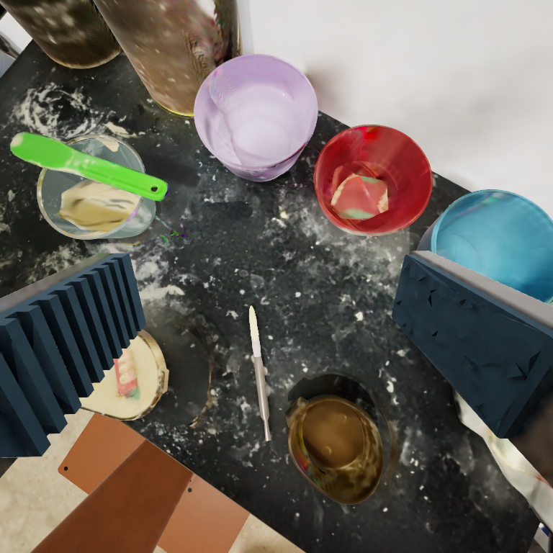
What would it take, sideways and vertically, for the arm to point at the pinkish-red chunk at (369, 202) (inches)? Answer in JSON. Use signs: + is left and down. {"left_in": -4, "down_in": 0}
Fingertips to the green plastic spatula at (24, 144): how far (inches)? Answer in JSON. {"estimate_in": 12}
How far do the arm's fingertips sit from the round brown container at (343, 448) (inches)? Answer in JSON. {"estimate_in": 9}
